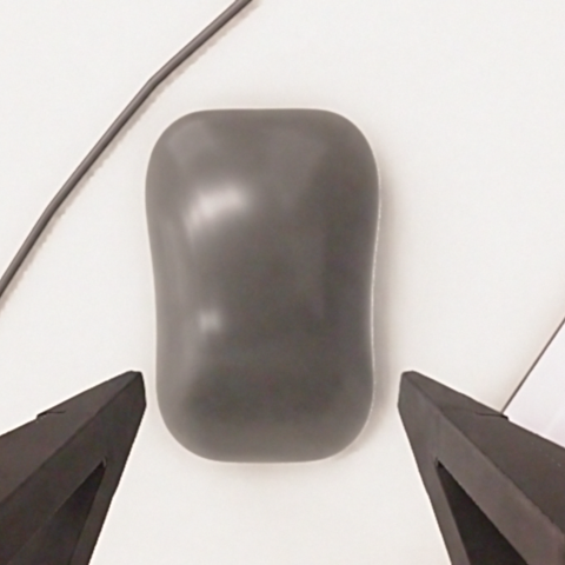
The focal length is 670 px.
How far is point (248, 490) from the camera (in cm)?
21.8
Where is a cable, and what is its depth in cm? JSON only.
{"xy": [185, 52], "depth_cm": 18.5}
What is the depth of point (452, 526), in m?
0.132
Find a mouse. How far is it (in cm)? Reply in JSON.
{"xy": [292, 206], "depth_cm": 16.2}
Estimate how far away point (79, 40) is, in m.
0.188
